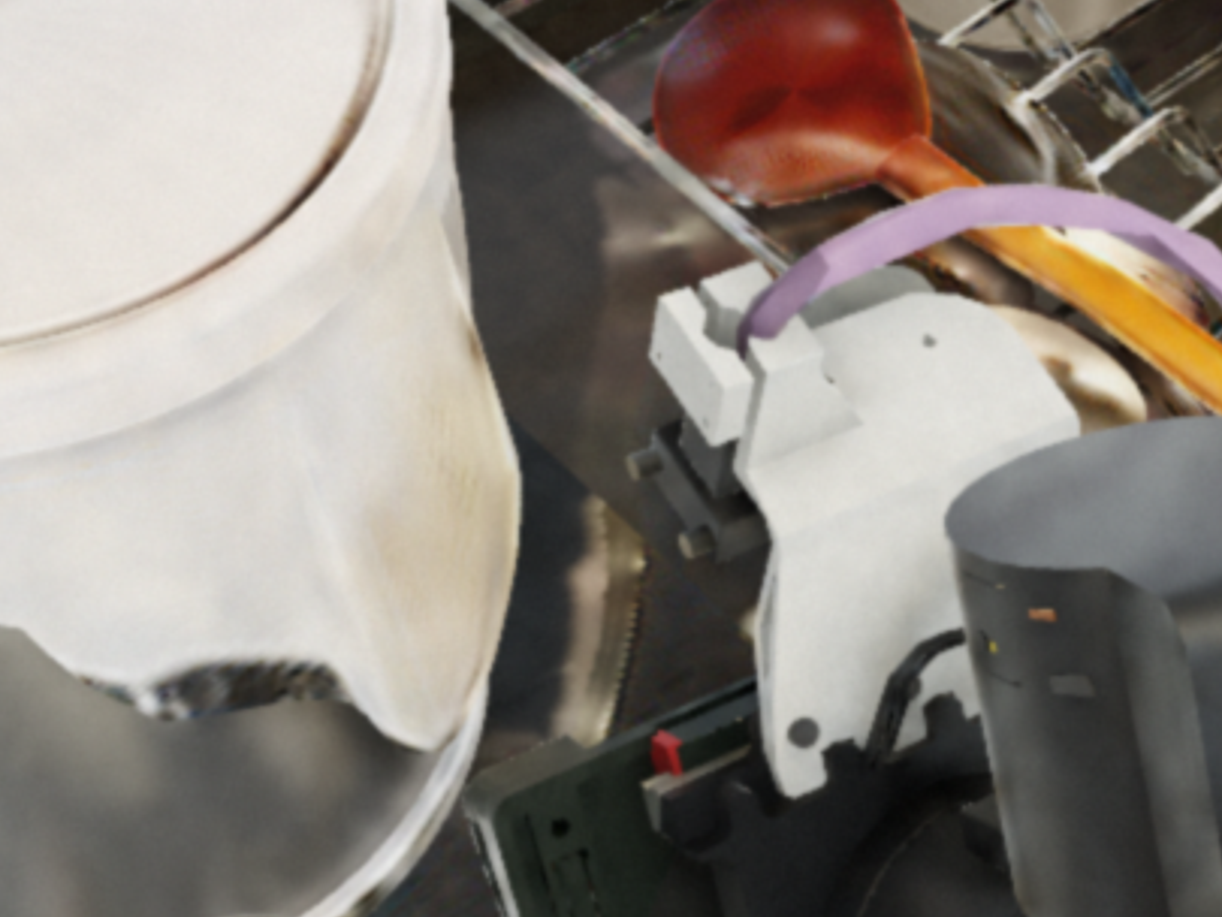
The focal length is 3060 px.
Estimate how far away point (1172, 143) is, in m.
0.751
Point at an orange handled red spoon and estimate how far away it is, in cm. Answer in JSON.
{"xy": [819, 40], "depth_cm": 67.1}
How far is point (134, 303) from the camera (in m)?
0.493
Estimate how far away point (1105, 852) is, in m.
0.414
